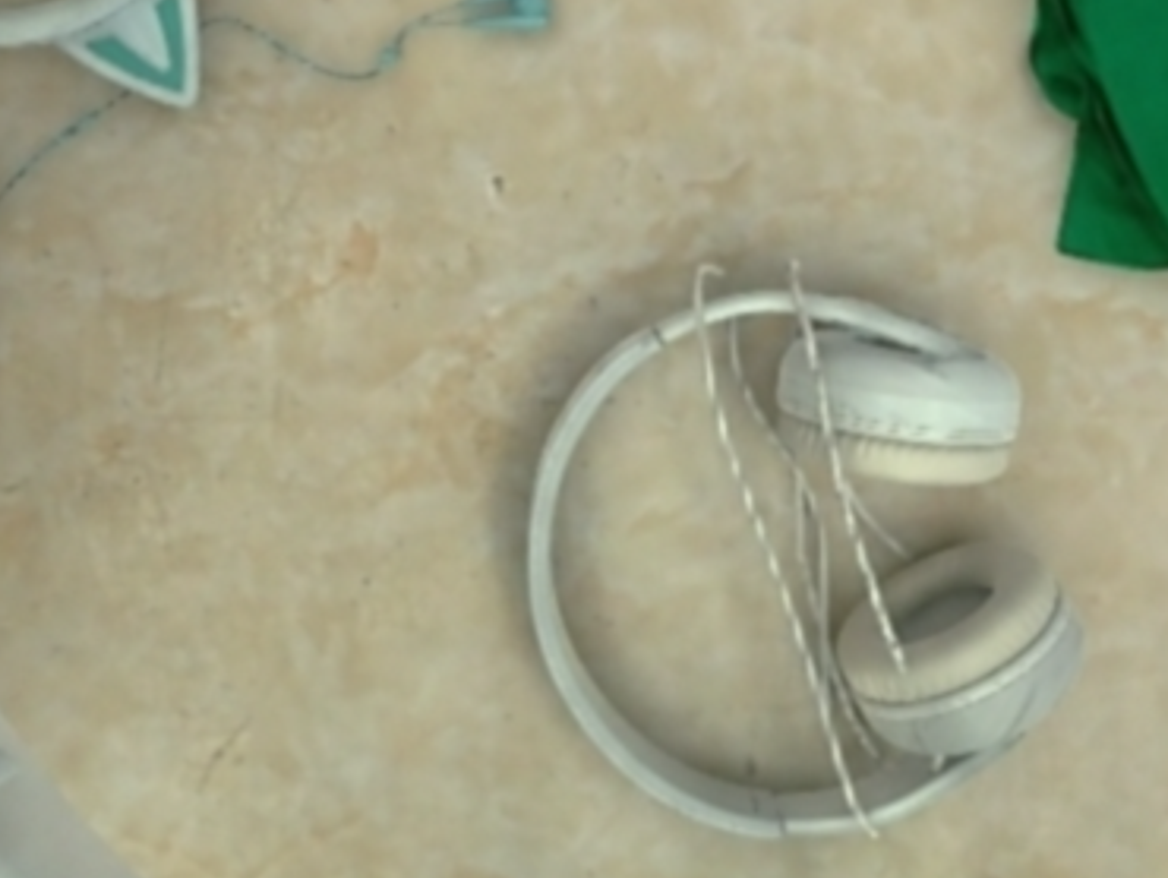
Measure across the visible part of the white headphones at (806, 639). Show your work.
Real span ≈ 19.1 cm
Edges: (575, 391), (948, 792)
Span in the image = √((948 - 575)² + (792 - 391)²) = 548 px
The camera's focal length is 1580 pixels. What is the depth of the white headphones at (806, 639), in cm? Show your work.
Distance from the camera = focal length · real span / span in the image = 1580 · 19.1 / 548 = 55.1 cm
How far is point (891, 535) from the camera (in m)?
0.600
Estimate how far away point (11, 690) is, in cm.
56.7
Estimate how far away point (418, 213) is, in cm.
58.7
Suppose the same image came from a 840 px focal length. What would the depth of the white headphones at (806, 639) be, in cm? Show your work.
Distance from the camera = focal length · real span / span in the image = 840 · 19.1 / 548 = 29.3 cm
